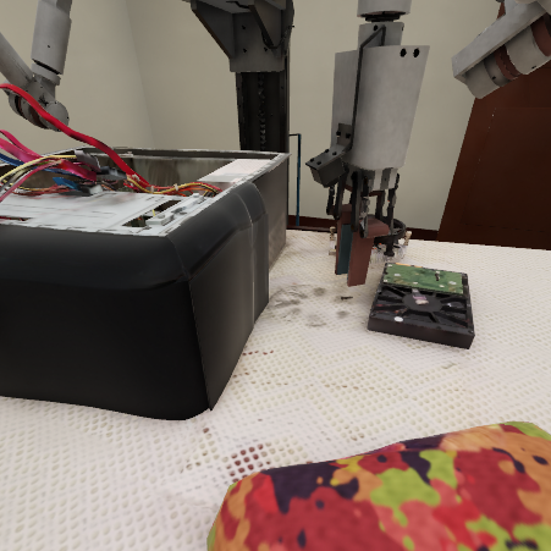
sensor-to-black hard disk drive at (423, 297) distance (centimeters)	39
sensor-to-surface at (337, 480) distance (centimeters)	15
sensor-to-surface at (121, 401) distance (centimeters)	25
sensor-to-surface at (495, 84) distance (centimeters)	55
